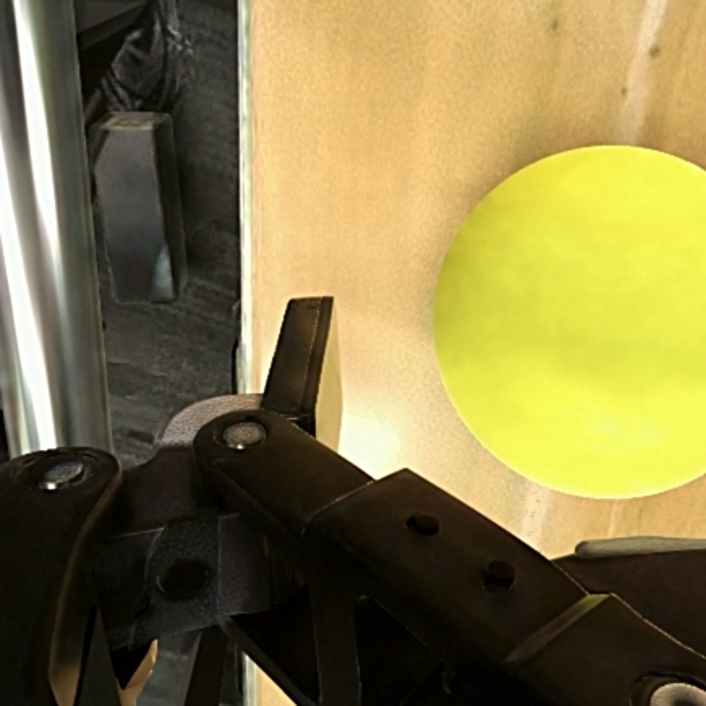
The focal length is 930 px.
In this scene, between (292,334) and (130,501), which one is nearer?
(130,501)

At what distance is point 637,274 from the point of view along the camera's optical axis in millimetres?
127

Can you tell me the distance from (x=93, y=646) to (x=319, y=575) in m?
0.022

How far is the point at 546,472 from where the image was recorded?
14.4cm

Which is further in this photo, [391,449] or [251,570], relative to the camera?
[391,449]

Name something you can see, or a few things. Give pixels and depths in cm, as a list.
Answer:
- yellow ball (635, 297): 12.7 cm

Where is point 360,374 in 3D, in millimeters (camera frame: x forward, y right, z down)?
(197, 2, 5)

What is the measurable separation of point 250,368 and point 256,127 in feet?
0.212

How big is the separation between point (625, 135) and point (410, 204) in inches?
1.68

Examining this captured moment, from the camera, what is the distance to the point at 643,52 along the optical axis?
6.38 inches

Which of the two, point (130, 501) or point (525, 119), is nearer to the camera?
point (130, 501)

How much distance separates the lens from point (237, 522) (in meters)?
0.101

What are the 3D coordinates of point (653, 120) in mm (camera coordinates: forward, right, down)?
(168, 56, -43)

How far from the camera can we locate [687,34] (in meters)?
0.160

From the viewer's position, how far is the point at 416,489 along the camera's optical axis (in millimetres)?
87

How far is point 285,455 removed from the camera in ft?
0.329

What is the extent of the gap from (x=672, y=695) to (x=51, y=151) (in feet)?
0.579

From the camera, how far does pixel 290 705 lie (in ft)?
0.805
